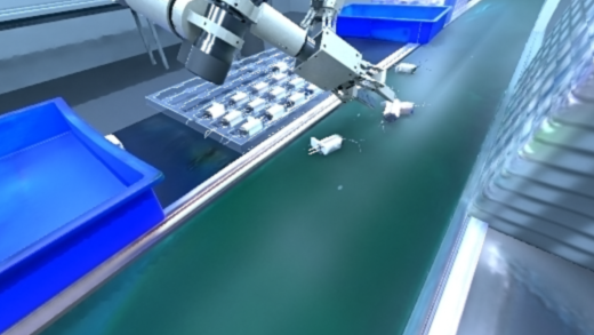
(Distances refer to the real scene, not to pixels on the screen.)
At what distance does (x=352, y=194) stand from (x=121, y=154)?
12.94 inches

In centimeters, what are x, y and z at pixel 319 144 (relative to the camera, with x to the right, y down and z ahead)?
(3.8, -4.1, 45.5)

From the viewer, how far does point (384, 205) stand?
370 millimetres

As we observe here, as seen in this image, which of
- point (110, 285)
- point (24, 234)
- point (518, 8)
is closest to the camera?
point (110, 285)

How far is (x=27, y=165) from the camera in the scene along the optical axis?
46.4 cm

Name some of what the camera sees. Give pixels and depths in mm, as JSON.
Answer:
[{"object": "blue bin", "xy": [352, 22], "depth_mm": 996}]

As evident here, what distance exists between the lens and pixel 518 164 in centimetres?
26.8

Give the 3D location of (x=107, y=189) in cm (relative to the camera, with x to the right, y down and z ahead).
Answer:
(-30.4, 3.5, 40.1)

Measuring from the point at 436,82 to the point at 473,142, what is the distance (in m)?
0.273

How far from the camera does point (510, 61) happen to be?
77.7 cm

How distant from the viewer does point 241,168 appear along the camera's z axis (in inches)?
17.14

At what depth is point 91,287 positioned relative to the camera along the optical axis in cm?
28.2

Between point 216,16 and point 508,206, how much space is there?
0.423 meters

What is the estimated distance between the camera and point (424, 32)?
34.82 inches

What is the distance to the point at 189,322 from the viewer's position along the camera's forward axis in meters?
0.258

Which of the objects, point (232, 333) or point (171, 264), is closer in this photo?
point (232, 333)

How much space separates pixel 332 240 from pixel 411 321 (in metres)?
0.117

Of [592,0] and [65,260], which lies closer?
[65,260]
